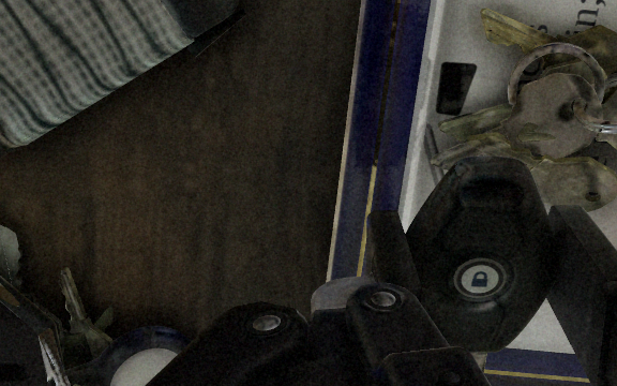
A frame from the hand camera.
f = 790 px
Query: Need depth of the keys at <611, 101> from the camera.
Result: Around 232mm.
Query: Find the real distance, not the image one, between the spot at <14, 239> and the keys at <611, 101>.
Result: Around 187mm.
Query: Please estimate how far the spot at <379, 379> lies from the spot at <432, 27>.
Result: Around 127mm.
